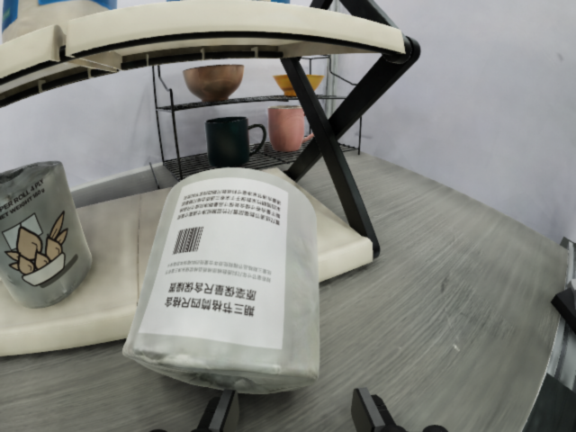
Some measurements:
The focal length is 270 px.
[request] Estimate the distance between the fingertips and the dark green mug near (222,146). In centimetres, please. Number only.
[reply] 44
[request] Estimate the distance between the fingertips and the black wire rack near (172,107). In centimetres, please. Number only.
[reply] 40
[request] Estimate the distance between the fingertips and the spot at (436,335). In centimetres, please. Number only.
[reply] 14
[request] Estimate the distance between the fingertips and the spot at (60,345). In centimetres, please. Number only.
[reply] 20
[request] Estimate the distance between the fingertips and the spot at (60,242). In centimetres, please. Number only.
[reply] 22
